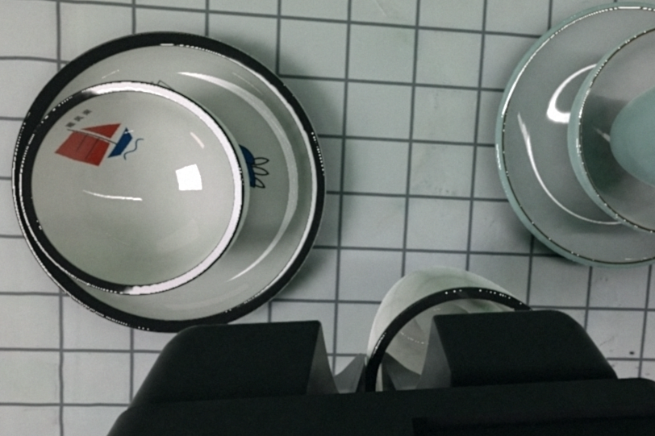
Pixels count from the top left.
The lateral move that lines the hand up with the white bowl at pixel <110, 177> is 15.7 centimetres to the left.
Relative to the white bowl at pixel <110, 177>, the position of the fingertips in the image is lower.
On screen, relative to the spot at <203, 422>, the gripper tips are higher.
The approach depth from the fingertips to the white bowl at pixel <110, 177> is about 10.4 centimetres.
